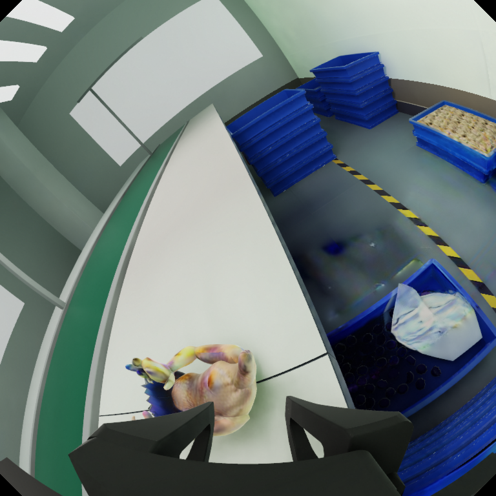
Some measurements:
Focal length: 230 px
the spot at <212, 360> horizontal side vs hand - Left
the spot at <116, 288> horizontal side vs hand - Left
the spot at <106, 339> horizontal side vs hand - Left
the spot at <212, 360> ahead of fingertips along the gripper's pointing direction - 7.0 centimeters
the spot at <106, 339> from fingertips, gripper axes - Left by 26.6 centimeters / down by 5.1 centimeters / forward by 25.6 centimeters
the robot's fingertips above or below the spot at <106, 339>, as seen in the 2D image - Below
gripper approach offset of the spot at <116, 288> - 33.9 centimeters
